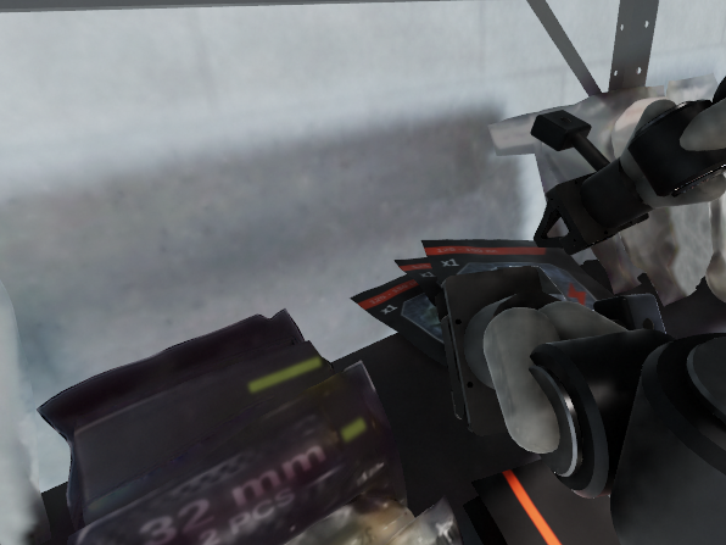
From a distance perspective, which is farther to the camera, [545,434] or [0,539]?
[0,539]

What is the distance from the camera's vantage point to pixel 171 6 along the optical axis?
0.963 feet

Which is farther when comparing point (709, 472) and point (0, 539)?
point (0, 539)

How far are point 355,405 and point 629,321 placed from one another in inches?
7.00

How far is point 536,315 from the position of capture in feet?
0.670

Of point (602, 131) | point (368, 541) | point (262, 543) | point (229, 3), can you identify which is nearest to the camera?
point (262, 543)

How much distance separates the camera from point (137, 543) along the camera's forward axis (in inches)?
6.85

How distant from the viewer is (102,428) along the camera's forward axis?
23.3 centimetres

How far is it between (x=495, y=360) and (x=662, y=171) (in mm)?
223

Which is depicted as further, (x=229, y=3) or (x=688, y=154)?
(x=229, y=3)

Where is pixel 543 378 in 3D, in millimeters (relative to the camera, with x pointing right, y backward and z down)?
(70, -159, 41)

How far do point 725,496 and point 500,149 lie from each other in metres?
0.532

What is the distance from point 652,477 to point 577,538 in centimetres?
18.4

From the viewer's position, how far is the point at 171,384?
28.6 centimetres

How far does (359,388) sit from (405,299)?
0.340 meters

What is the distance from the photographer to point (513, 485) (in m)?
0.279

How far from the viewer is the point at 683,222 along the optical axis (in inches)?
20.42

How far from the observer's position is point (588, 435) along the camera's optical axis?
5.51 inches

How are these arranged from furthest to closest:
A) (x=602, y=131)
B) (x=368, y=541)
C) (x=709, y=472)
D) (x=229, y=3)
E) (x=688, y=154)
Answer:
(x=602, y=131) → (x=229, y=3) → (x=688, y=154) → (x=368, y=541) → (x=709, y=472)

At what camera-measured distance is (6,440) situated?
32.0 centimetres

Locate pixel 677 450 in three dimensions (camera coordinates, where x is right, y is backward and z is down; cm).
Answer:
(7.2, -9.2, 4.0)

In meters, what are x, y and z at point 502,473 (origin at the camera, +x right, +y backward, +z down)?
(0.098, -0.289, 0.141)

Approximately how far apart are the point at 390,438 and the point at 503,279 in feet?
0.417
